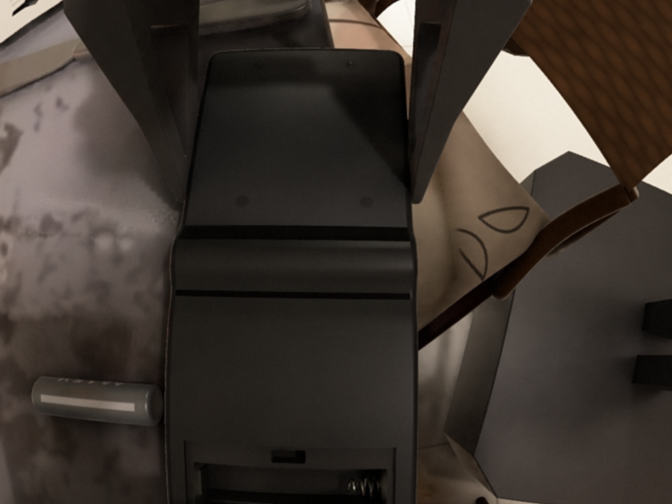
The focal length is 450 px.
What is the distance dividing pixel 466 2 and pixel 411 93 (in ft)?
0.18

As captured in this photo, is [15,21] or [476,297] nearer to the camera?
[15,21]

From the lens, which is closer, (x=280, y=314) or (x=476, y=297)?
(x=280, y=314)

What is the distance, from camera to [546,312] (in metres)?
0.67

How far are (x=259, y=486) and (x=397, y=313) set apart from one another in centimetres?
7.2

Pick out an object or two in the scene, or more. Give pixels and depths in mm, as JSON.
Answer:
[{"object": "grey battery", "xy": [83, 392], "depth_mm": 133}, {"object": "black battery-powered gadget", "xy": [304, 331], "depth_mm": 128}]

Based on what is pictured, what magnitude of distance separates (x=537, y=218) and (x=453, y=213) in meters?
0.10

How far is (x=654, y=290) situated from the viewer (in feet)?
2.21

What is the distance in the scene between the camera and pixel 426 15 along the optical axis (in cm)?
12.9

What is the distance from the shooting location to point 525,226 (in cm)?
42.3

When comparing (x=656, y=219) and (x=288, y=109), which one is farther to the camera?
(x=656, y=219)

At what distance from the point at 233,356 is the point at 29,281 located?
100 mm

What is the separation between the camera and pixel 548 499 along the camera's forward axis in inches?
23.93

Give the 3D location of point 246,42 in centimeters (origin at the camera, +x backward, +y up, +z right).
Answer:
(-17.3, 8.7, -3.8)

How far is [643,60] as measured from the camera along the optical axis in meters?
0.31

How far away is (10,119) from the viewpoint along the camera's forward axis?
0.554 feet

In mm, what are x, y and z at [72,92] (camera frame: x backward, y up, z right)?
(-170, 71, -117)

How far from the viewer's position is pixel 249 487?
13.2 centimetres
